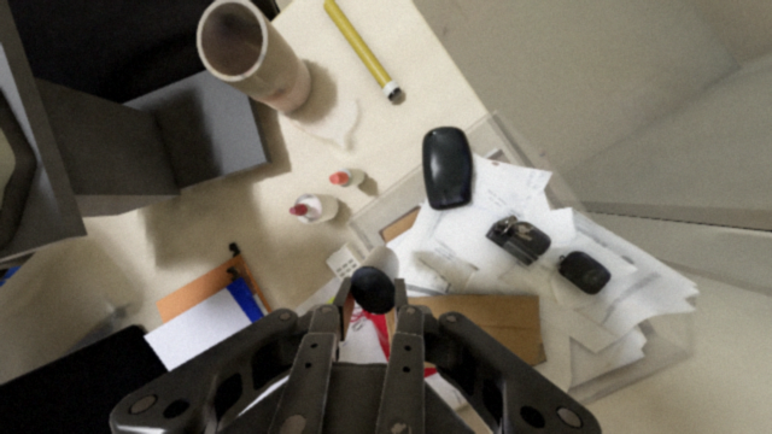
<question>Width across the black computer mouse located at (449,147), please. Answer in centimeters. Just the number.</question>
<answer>6.3</answer>
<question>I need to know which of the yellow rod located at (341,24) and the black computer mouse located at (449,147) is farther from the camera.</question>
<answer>yellow rod</answer>
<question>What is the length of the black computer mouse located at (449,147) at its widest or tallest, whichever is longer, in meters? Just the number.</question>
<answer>0.102</answer>
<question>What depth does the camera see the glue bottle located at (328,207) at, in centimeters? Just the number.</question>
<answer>33.0</answer>
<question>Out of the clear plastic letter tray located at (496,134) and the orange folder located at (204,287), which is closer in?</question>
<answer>clear plastic letter tray</answer>
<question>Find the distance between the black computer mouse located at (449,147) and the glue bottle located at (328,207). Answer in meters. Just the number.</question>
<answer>0.184</answer>
